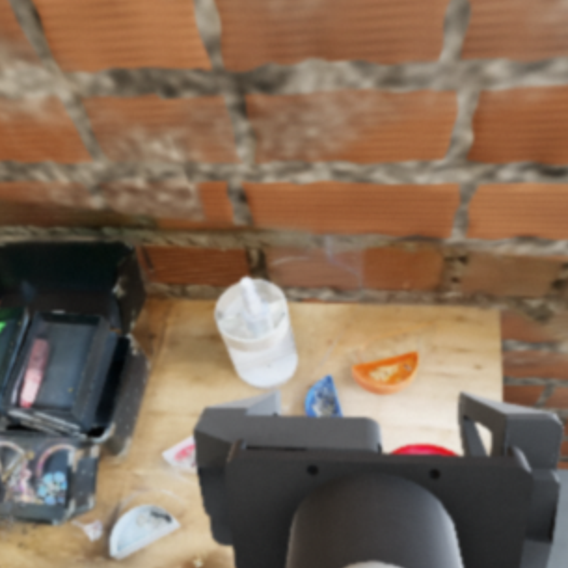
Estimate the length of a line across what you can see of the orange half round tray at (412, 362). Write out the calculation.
Real size ≈ 9.5 cm
Opposite edges: (357, 383), (417, 369)
Size in the image = √((417 - 357)² + (383 - 369)²) = 62 px
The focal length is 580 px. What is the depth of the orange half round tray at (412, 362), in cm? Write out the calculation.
Distance = focal length · real size / size in the image = 580 · 9.5 / 62 = 88.9 cm
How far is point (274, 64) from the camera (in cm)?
61.7
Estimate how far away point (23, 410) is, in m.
0.774
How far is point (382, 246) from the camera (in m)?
0.849
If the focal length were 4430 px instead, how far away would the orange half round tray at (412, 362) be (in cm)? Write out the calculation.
Distance = focal length · real size / size in the image = 4430 · 9.5 / 62 = 678.8 cm
